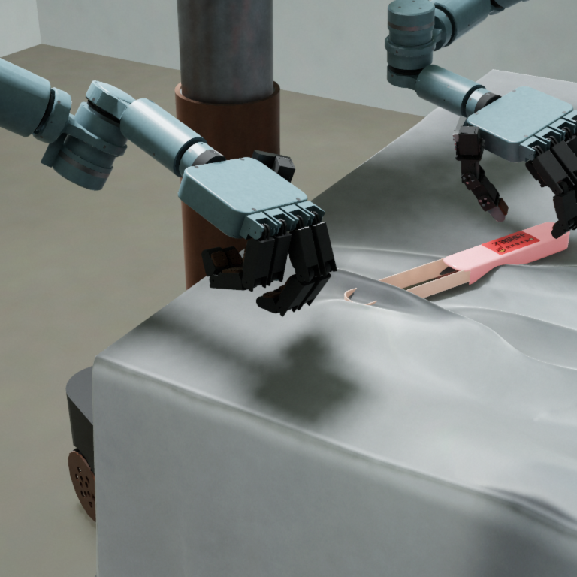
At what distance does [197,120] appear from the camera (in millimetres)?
1406

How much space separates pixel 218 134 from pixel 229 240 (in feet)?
0.565

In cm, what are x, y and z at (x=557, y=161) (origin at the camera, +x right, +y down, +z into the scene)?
(31.6, -14.9, 114.8)

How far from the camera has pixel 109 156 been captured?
1069mm

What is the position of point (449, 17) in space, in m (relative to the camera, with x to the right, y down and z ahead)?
(0.224, -0.377, 1.355)

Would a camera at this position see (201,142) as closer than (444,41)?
Yes

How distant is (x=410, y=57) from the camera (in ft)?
4.281

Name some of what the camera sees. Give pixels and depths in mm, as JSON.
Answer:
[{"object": "pink chopstick case sleeve", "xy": [531, 244], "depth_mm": 1216}]

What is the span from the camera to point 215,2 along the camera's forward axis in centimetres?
132.3

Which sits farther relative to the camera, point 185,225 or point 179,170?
point 185,225

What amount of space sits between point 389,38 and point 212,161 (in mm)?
448

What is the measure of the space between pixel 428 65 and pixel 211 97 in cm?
31.0

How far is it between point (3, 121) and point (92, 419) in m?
0.801

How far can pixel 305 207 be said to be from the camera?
3.182 ft

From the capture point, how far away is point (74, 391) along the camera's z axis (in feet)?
5.811

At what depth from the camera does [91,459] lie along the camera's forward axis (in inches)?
68.88

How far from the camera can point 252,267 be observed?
3.033 ft

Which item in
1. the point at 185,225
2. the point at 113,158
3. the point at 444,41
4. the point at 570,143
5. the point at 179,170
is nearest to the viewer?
the point at 179,170
